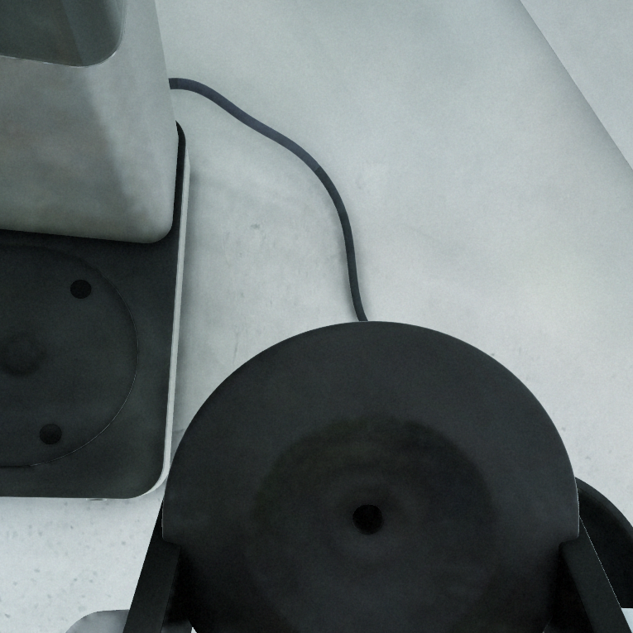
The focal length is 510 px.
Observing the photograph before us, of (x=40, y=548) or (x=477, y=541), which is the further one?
(x=40, y=548)

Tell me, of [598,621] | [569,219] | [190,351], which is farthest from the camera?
[569,219]

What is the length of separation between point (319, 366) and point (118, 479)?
0.811ft

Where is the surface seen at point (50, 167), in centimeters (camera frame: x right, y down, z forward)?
(-12.8, -6.8, 26.2)

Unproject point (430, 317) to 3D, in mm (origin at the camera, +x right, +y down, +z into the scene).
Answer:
(90, 4, 405)

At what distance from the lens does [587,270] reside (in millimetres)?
440

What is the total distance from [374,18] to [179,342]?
32.0 centimetres

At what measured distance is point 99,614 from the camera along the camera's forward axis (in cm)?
8.9

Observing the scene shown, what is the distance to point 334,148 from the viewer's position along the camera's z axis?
43.3 centimetres

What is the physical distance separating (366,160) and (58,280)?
24.9cm

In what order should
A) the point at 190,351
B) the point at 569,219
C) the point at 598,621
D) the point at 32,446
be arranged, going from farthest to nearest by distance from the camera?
1. the point at 569,219
2. the point at 190,351
3. the point at 32,446
4. the point at 598,621

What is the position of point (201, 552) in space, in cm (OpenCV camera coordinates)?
(-2.4, 4.9, 9.8)

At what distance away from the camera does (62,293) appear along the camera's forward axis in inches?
12.82

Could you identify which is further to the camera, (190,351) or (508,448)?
(190,351)

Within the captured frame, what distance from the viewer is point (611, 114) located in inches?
18.62

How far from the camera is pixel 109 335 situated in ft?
1.06

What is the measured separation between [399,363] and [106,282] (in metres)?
0.28

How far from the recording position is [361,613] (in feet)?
0.33

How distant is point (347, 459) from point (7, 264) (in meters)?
0.30

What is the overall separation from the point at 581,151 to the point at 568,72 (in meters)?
0.07

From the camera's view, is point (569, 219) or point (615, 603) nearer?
point (615, 603)

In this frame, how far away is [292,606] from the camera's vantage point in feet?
0.32

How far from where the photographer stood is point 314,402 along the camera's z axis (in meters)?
0.10
